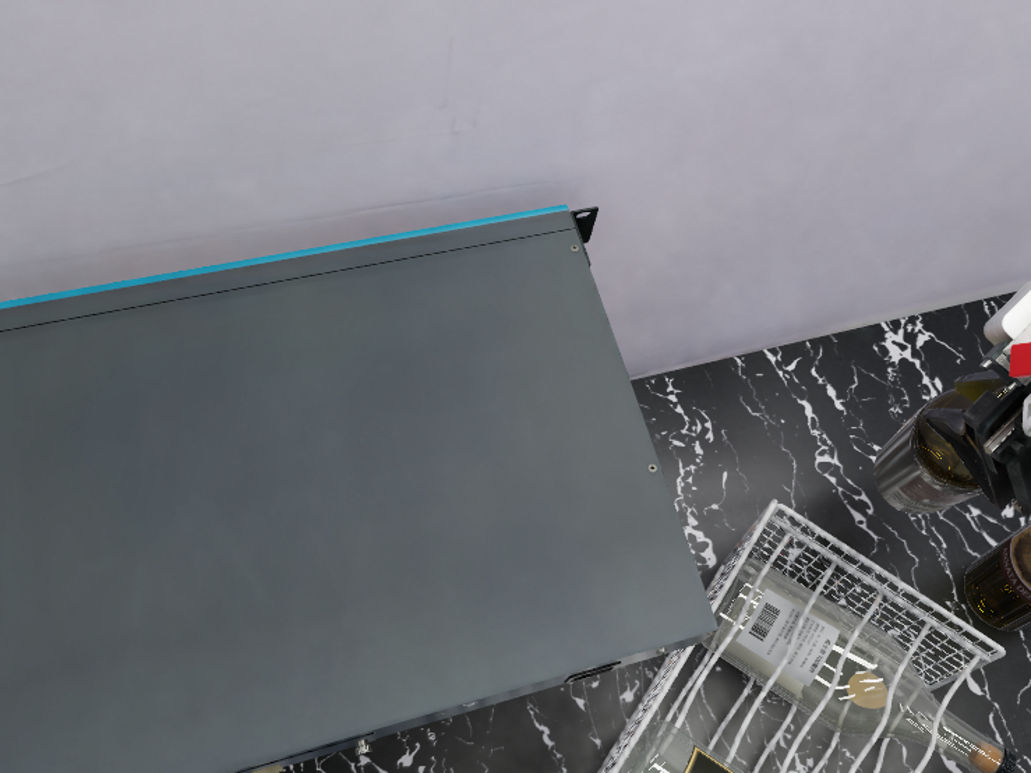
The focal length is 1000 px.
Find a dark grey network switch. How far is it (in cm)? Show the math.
Location: (165, 470)
Opposite edges: (178, 272), (283, 772)
Apparent size = √((283 − 178)² + (772 − 272)²) = 511 px
True size ≈ 29.3 cm
Distance = focal length × true size ÷ apparent size = 1000 × 29.3 ÷ 511 = 57.3 cm
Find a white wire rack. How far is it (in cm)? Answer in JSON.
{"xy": [728, 569], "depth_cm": 81.6}
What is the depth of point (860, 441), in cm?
98.2
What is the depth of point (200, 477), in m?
0.551
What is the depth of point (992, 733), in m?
0.859
